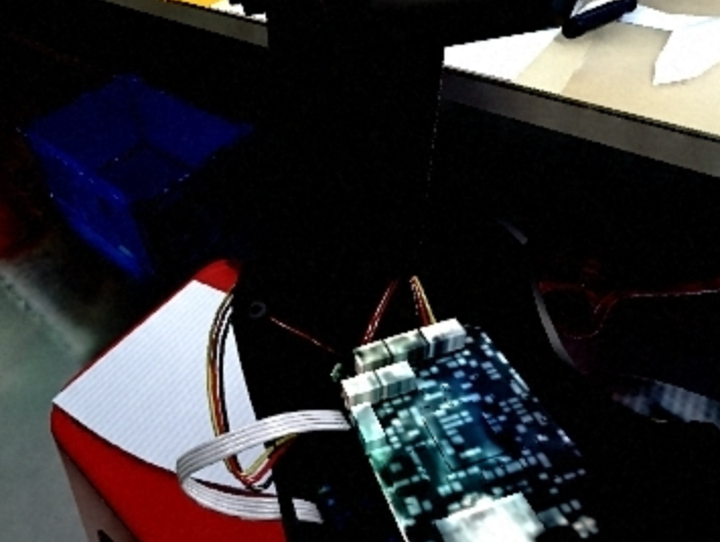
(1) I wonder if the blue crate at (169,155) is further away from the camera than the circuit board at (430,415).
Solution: yes
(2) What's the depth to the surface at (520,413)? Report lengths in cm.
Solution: about 11.0 centimeters
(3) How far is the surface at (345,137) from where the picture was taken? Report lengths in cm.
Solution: about 9.1 centimeters
